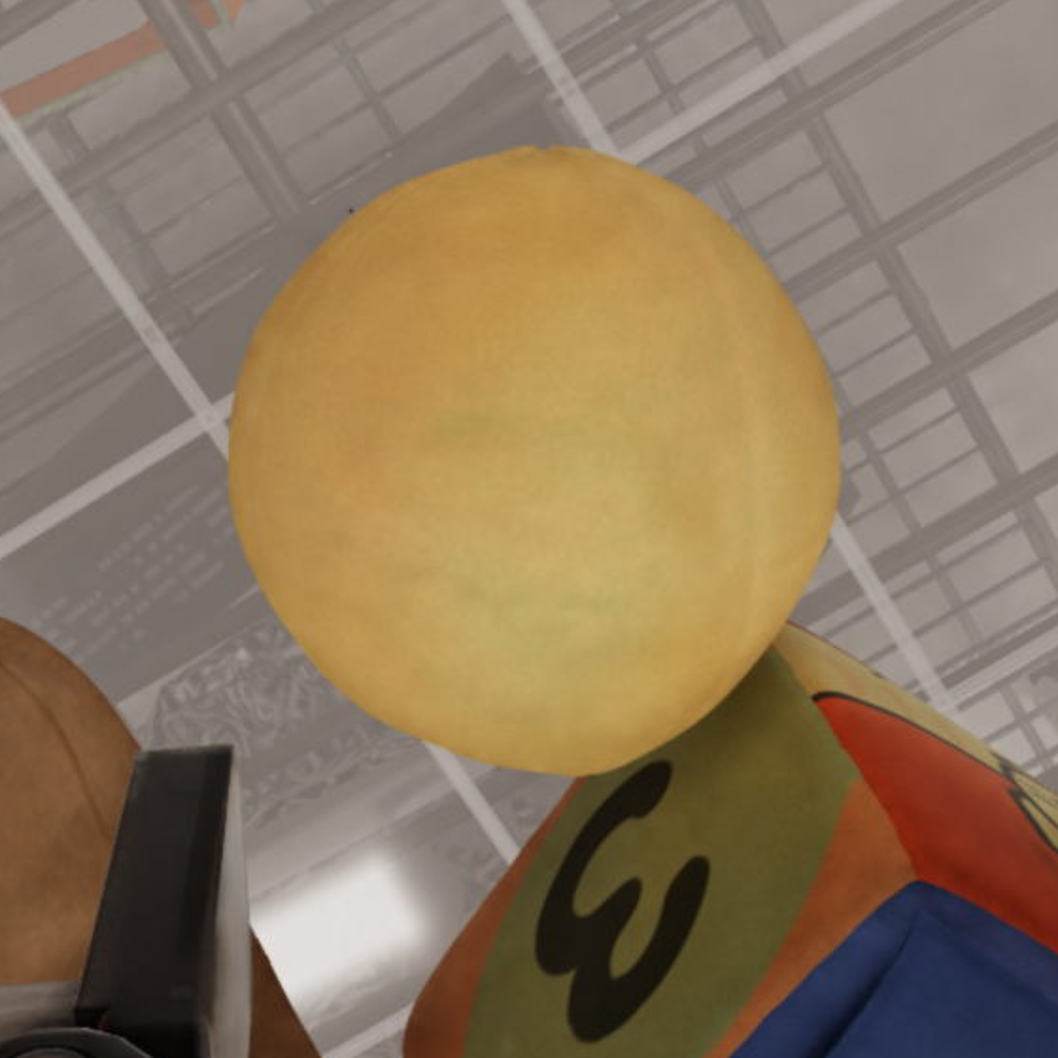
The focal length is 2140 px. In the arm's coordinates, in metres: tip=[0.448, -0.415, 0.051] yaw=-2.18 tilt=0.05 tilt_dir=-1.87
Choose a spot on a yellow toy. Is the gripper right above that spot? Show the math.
Yellow toy: at (427, 488)
Spot straight below the gripper: (690, 552)
Error right in the image: about -0.025 m
Error up in the image: about 0.008 m
Image right, in the arm's axes = (cos(yaw), sin(yaw)) = (cos(-2.18), sin(-2.18)) = (-0.572, -0.820)
Image up, in the arm's axes = (-sin(yaw), cos(yaw)) = (0.820, -0.572)
Move = error right * image right + error up * image up = -0.025 * (-0.572, -0.820) + 0.008 * (0.820, -0.572) = (0.021, 0.016) m
Goal = tip + move = (0.448, -0.415) + (0.021, 0.016) = (0.469, -0.399) m
Distance to move = sqrt(0.021^2 + 0.016^2) = 0.026 m
Lined up (within 0.02 m)? 0.026 >= 0.02, so no
